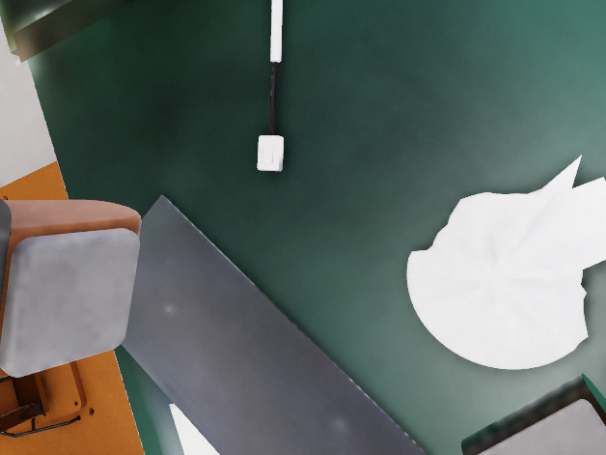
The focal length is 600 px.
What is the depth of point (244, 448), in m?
0.319
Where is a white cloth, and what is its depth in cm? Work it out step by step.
Pixel: (522, 258)
Opposite edges: (497, 194), (557, 360)
Size in the image = √((557 - 497)² + (360 - 194)²) = 177 px
Actual size ≈ 7.9 cm
Depth = focal length · actual size / size in the image = 600 · 7.9 / 177 = 26.8 cm
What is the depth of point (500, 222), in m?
0.284
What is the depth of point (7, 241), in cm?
9.1
